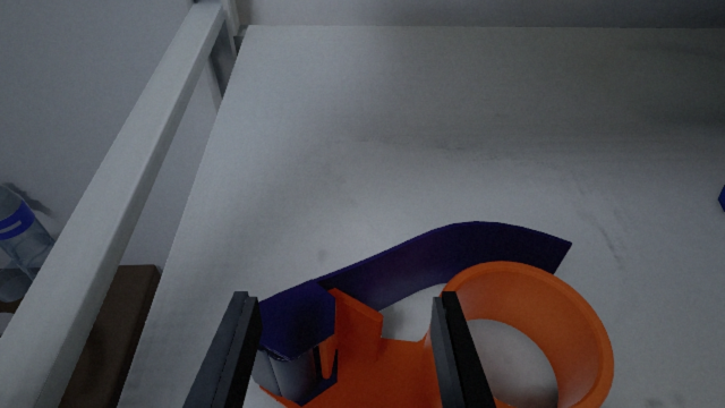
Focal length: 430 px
Find the distance between pixel (10,316) and the camera. Answer: 62.6cm
I need to know which is nearer the camera, pixel (332,317) or pixel (444,345). Answer: pixel (444,345)
the depth at pixel (249,321)? Answer: 12.0cm
Length of the straight line joining pixel (10,316) and pixel (300,360)? Answer: 67.6cm
Of pixel (300,360) and pixel (338,376), which is a longer way from the camera? Answer: pixel (338,376)
Depth reading at pixel (545,336)? Answer: 21.9cm
